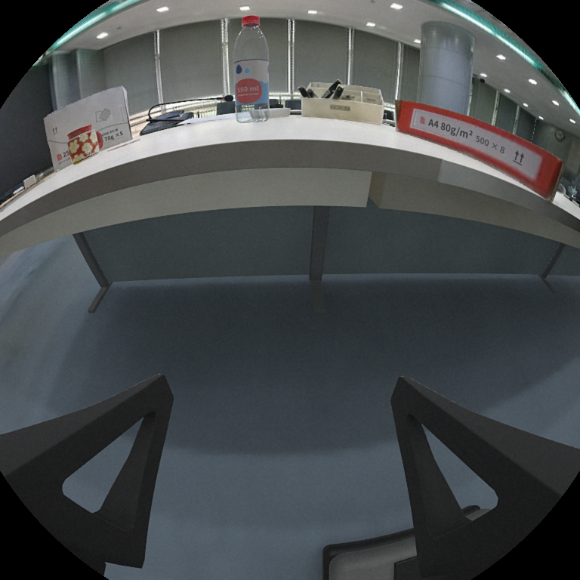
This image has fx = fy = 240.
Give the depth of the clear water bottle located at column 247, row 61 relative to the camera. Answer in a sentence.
The camera is separated from the clear water bottle located at column 247, row 61 by 25.8 centimeters.
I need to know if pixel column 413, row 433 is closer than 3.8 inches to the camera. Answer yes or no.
Yes.
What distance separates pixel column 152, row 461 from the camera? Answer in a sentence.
The range from the camera to pixel column 152, row 461 is 5.8 centimeters.
